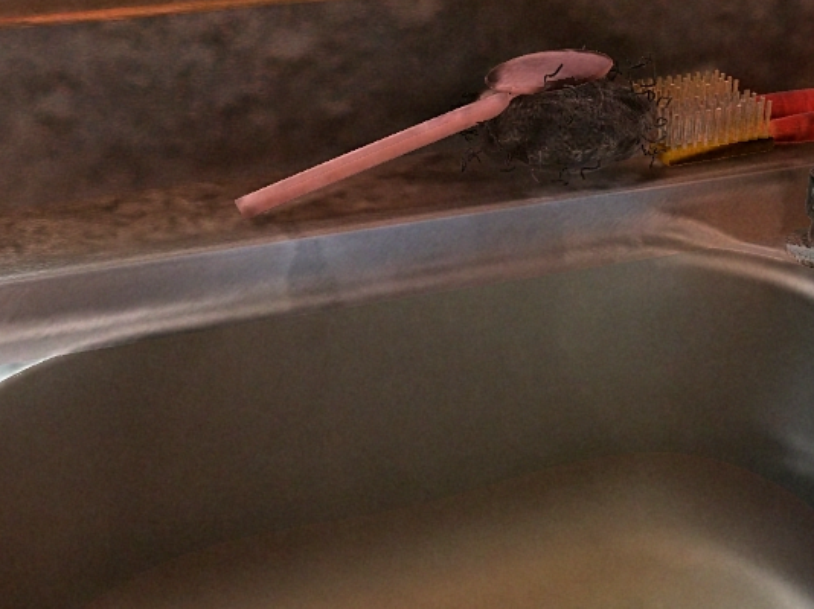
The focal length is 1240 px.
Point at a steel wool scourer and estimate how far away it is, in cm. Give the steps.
Location: (604, 119)
Opposite edges: (465, 138), (658, 111)
Size in the image = √((658 - 465)² + (138 - 111)²) = 195 px
Real size ≈ 9.6 cm
Depth = focal length × real size / size in the image = 1240 × 9.6 / 195 = 61.0 cm
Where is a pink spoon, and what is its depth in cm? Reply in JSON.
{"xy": [517, 76], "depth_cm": 59.0}
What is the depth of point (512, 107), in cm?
58.6
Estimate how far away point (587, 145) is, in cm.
57.9
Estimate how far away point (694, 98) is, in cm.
65.7
